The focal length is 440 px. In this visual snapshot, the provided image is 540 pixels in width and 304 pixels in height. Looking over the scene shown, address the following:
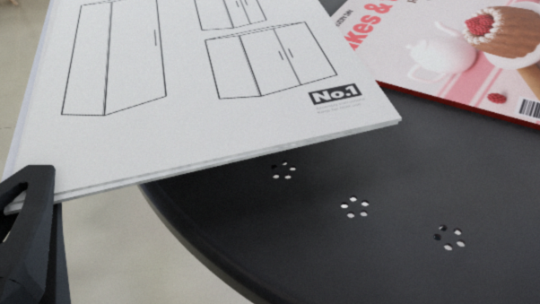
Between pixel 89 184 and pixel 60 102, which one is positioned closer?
pixel 89 184

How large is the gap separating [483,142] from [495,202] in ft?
0.17

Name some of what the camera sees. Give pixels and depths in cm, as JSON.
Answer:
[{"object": "white booklet", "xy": [158, 176], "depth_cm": 22.0}]

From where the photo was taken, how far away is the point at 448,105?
1.053 feet

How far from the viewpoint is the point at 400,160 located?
0.29 metres

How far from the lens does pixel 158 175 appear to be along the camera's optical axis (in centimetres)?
22.0

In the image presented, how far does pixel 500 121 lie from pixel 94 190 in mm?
266

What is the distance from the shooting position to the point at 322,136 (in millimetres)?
230

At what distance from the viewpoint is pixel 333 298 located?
222 mm

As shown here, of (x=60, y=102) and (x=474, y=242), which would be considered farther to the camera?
(x=60, y=102)

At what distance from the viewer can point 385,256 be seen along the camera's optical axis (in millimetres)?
236

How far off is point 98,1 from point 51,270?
25.2cm

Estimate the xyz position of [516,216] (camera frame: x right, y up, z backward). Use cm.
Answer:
(14.1, -3.7, -24.7)

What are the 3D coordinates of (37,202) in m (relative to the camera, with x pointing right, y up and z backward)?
(-0.105, -0.023, -0.201)

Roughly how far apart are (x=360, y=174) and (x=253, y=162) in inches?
2.79

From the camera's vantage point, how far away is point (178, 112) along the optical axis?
0.25 metres

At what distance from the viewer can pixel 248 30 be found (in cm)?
31.3

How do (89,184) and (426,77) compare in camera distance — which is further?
(426,77)
